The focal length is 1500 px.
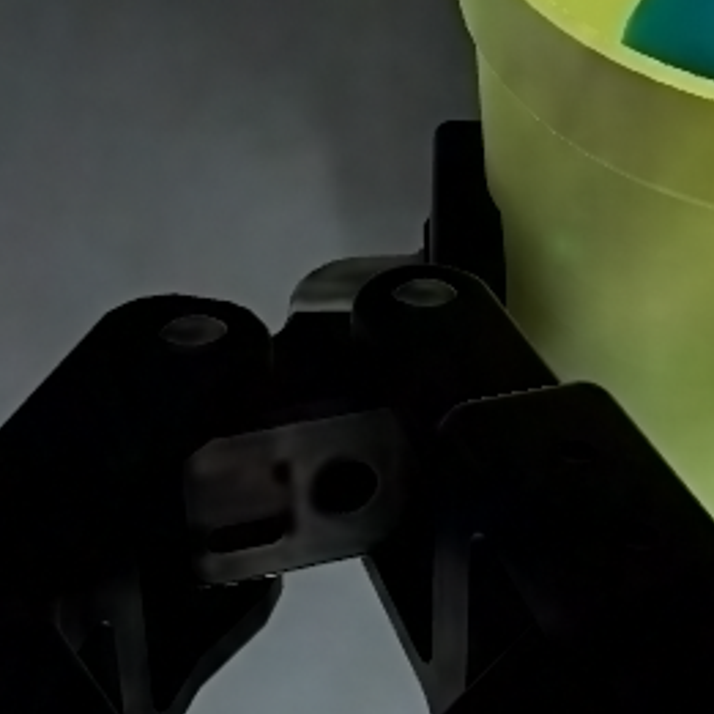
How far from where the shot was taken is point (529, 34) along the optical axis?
112mm

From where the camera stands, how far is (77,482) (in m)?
0.100

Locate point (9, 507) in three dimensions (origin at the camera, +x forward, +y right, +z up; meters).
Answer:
(0.098, -0.022, -0.009)

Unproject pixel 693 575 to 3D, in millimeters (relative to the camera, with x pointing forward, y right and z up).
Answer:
(84, 19, -12)

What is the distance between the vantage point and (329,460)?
0.395ft

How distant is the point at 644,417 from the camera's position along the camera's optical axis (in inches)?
5.60

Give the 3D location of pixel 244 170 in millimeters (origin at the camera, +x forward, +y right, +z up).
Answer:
(193, -14, 24)

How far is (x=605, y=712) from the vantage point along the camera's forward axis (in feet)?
0.265

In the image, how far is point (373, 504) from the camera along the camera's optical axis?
124mm

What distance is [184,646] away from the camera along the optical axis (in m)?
0.121

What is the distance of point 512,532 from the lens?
3.58 inches

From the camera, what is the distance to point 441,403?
0.351 feet
